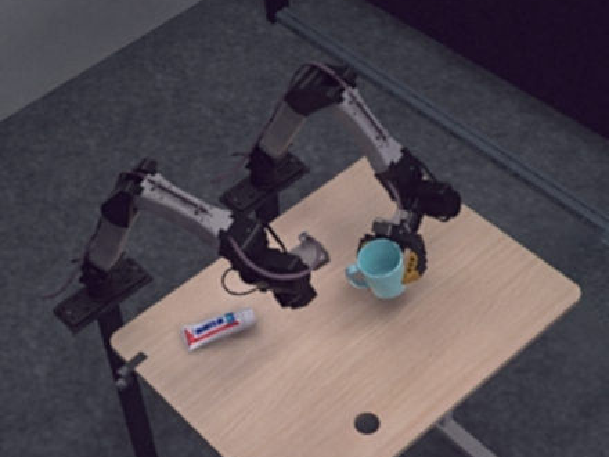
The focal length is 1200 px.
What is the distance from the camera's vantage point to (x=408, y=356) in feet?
7.946

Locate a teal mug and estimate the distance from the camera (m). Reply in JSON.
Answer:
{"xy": [379, 262], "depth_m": 2.455}

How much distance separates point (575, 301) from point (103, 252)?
0.974m

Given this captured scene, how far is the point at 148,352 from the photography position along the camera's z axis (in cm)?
245.2

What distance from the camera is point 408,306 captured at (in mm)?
2504

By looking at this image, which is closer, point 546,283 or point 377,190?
point 546,283

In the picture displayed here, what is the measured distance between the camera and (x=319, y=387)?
2.382 meters

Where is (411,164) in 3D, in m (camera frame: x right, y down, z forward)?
(0.216, -0.130, 2.433)

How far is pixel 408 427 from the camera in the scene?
2.314 m

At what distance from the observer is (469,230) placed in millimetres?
2634

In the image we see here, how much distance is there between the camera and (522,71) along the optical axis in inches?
149.00

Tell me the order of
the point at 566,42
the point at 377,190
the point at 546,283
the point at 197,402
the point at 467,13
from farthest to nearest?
1. the point at 467,13
2. the point at 566,42
3. the point at 377,190
4. the point at 546,283
5. the point at 197,402

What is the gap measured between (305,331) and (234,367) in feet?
0.548

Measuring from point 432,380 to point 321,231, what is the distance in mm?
450

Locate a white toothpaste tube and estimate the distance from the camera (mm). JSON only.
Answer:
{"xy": [234, 324], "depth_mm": 2451}

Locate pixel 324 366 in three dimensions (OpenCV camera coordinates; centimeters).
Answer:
(4.0, 27.8, 241.4)

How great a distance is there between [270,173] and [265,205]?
0.103 meters

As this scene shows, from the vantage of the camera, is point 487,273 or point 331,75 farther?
point 487,273

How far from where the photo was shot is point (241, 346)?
2.453 m
